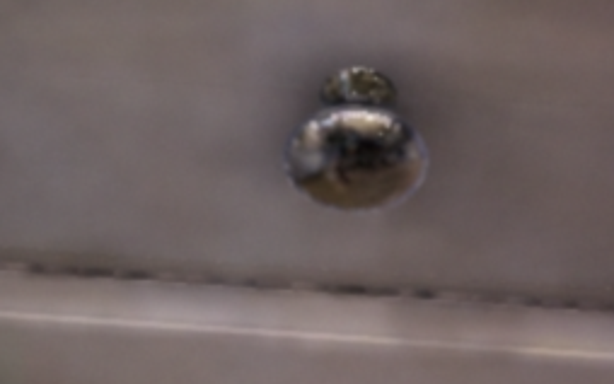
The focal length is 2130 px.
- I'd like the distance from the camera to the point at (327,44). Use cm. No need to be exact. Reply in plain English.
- Looks like 46 centimetres.
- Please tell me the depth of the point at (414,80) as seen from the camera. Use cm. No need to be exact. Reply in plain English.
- About 46 centimetres.
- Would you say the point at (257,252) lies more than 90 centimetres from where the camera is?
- nope
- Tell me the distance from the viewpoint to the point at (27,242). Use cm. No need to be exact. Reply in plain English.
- That's 51 centimetres.
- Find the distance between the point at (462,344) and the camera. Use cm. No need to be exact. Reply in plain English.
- It's roughly 54 centimetres from the lens.
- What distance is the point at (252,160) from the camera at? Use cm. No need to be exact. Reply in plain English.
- Roughly 49 centimetres from the viewpoint.
